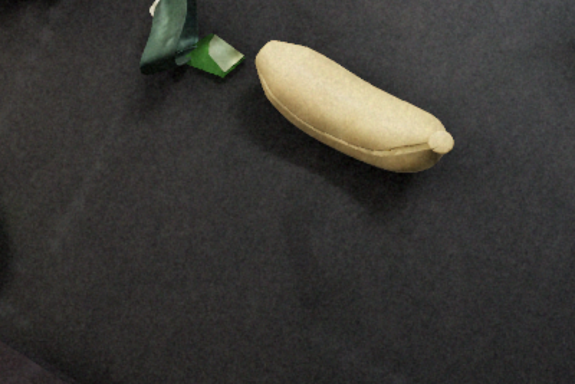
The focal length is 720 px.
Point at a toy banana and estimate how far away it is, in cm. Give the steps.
Location: (341, 115)
Opposite edges: (255, 62), (438, 162)
Size in the image = √((438 - 255)² + (162 - 62)²) = 209 px
True size ≈ 8.7 cm
Depth = focal length × true size / size in the image = 720 × 8.7 / 209 = 30.0 cm
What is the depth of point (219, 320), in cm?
33.3
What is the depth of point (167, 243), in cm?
34.5
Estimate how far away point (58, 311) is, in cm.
35.0
